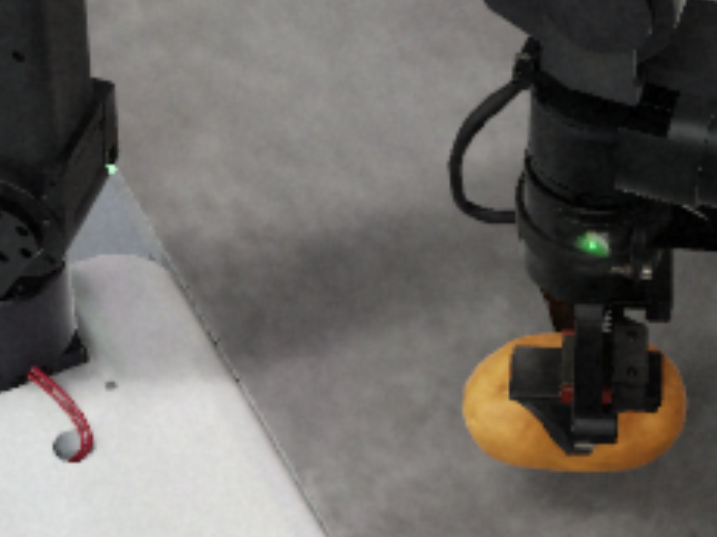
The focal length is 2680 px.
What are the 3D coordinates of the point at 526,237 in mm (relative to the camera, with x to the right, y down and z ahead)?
(66, -12, 1051)

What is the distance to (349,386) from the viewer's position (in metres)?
1.24

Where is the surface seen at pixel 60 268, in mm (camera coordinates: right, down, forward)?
(-133, 0, 1203)

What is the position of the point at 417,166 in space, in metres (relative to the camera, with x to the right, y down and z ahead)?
(0.029, -0.051, 1.326)

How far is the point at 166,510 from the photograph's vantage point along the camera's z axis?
118.8 cm

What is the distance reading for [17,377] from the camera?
4.039 ft

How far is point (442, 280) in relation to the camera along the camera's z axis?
127.6 centimetres

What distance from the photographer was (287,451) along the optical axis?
3.976 feet

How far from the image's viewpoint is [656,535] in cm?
117.5

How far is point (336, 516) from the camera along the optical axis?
1.19 meters

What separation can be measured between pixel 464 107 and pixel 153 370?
22.5 centimetres

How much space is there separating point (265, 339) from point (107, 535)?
0.433ft

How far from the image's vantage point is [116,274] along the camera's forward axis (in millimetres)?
1282

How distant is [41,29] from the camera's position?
1066 millimetres

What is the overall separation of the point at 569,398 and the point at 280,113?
346 millimetres
